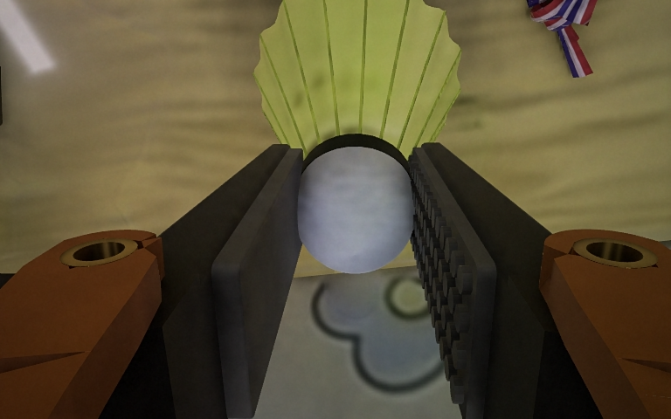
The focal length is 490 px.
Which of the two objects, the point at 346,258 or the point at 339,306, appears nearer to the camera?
the point at 346,258

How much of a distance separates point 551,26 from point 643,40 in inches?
1.52

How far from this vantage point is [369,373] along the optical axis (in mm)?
207

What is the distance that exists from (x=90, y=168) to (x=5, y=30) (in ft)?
0.206

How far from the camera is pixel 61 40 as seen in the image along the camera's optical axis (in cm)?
18.4

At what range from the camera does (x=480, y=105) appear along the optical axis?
191 mm

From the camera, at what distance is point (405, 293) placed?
0.238m

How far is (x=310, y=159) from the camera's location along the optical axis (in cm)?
10.4

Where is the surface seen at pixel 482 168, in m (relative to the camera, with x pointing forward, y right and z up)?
(0.210, 0.064, 0.018)

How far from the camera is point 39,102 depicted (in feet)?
0.659

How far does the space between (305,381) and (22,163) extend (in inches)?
6.34

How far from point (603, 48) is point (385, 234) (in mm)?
135

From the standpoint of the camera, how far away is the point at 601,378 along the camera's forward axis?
2.8 cm

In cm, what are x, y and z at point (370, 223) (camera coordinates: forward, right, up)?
(9.1, 0.7, -0.3)

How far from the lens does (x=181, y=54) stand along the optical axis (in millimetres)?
185

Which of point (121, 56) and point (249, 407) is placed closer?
point (249, 407)

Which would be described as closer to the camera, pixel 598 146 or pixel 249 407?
pixel 249 407
